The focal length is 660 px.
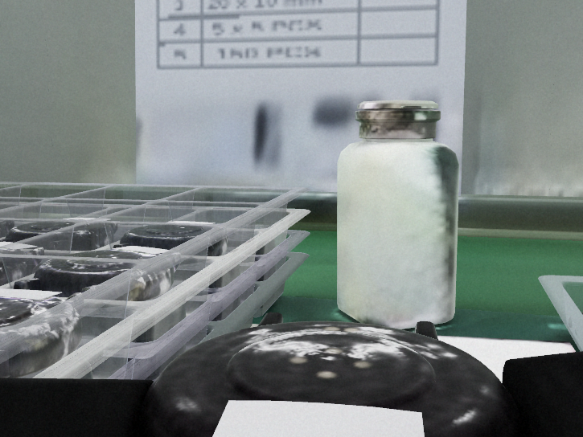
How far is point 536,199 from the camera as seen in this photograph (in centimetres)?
56.4

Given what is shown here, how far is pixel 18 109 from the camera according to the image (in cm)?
71.3

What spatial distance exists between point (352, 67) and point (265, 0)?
103mm

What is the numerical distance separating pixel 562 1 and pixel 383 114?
354mm

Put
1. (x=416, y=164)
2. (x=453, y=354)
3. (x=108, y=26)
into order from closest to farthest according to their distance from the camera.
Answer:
(x=453, y=354), (x=416, y=164), (x=108, y=26)

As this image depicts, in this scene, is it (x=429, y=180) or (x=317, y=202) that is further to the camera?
(x=317, y=202)

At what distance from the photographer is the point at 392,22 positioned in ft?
1.904

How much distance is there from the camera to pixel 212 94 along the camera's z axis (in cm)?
62.8

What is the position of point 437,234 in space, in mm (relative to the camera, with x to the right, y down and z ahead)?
(66, 7, 300)

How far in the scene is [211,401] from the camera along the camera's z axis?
0.234ft

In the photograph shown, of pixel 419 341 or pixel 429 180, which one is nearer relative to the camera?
pixel 419 341

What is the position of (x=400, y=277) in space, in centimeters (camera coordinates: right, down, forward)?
(4.9, 2.7, 29.6)

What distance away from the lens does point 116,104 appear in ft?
2.238

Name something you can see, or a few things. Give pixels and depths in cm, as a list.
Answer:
- white dispenser bottle (408, 213): 29.3 cm

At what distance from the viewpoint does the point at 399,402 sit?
70 mm

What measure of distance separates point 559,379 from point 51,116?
0.708m

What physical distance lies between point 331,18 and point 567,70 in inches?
8.29

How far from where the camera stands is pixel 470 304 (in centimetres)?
35.7
